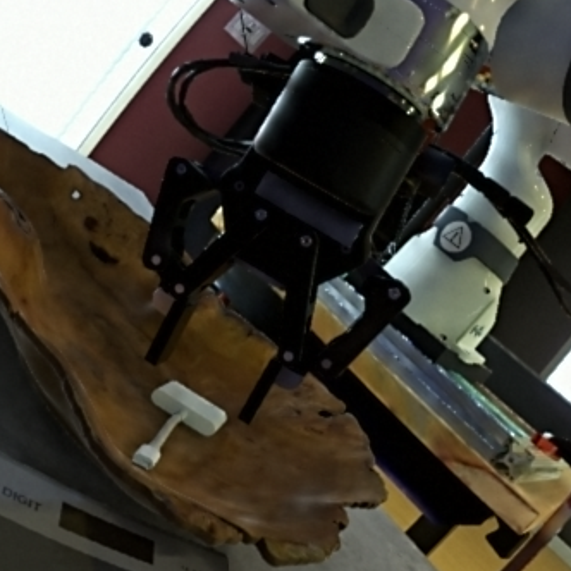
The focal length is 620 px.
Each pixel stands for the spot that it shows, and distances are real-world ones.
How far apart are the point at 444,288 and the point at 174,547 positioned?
57.2 centimetres

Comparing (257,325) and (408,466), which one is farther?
(257,325)

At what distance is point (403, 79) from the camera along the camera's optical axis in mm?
257

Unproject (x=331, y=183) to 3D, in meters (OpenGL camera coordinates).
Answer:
(0.020, 0.045, -0.271)

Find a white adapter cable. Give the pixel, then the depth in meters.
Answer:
(190, 408), 0.315 meters

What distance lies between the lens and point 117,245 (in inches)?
16.14

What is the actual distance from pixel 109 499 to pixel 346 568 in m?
0.148

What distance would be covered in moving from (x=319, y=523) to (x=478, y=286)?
21.04 inches

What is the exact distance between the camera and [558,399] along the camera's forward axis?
3.542ft

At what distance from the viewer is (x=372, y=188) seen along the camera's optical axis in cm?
27.8

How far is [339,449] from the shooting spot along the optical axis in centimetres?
34.1

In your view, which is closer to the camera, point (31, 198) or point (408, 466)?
point (31, 198)

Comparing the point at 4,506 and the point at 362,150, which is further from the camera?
the point at 362,150

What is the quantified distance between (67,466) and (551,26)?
1.039 feet

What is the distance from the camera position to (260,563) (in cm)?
27.5

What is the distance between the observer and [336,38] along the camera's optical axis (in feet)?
0.796

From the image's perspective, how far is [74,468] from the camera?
24.3 cm

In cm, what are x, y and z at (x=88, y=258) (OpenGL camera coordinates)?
(-12.5, 1.5, -38.1)
